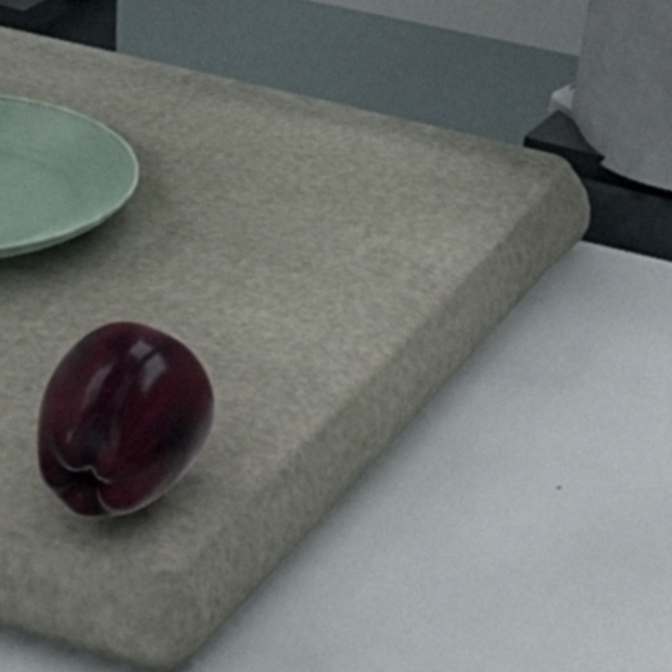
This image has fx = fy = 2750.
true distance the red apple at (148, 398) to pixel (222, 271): 0.22 m.
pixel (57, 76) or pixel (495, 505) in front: Pixel (495, 505).
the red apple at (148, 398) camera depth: 1.04 m.
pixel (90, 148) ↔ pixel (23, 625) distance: 0.34 m.
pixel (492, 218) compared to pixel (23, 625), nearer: Pixel (23, 625).
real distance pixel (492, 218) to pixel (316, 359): 0.18 m.
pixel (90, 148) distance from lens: 1.34 m.
